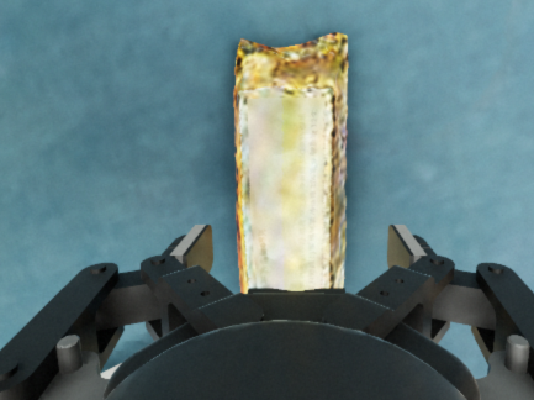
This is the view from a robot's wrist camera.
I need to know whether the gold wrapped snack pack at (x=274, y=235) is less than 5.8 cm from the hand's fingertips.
Yes
